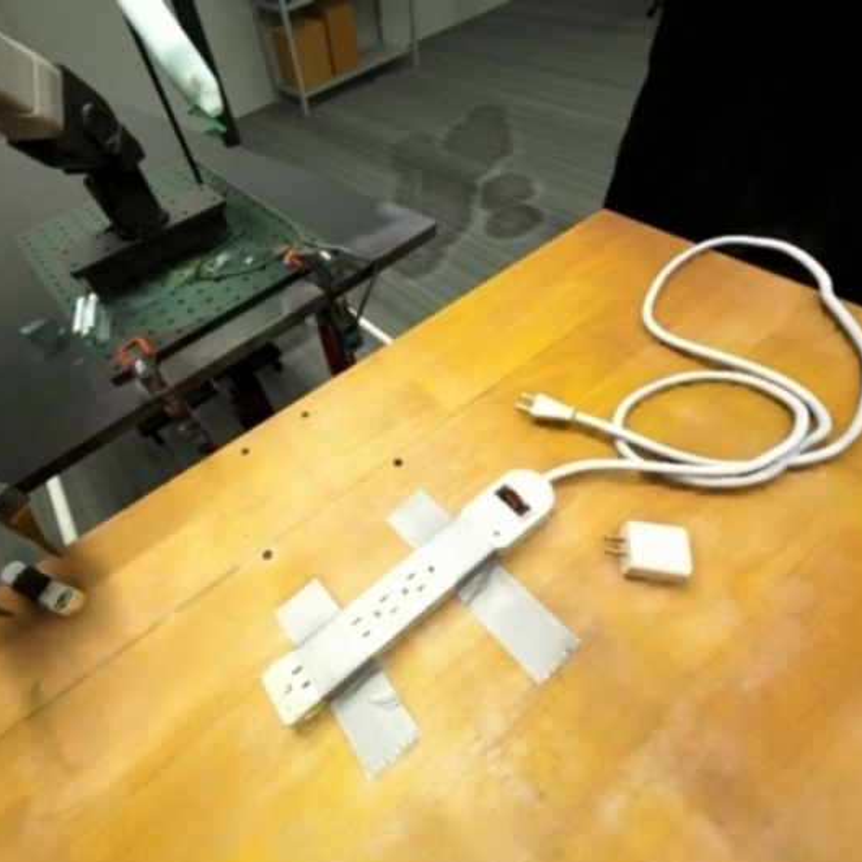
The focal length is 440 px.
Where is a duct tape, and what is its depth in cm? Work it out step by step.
Location: (499, 587)
Opposite edges: (409, 498), (561, 663)
Apparent size = √((561 - 409)² + (663 - 498)²) = 224 px
True size ≈ 18.8 cm
Distance = focal length × true size / apparent size = 440 × 18.8 / 224 = 36.9 cm
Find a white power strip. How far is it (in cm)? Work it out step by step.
Location: (398, 605)
Opposite edges: (358, 636), (439, 566)
Apparent size = √((439 - 358)² + (636 - 566)²) = 107 px
True size ≈ 8.5 cm
Distance = focal length × true size / apparent size = 440 × 8.5 / 107 = 35.0 cm
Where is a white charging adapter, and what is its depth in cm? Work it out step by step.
Location: (654, 556)
Opposite edges: (644, 576), (651, 524)
Apparent size = √((651 - 644)² + (576 - 524)²) = 52 px
True size ≈ 4.2 cm
Distance = focal length × true size / apparent size = 440 × 4.2 / 52 = 35.5 cm
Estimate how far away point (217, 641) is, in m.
0.38
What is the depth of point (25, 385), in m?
0.49
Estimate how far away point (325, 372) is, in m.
1.62
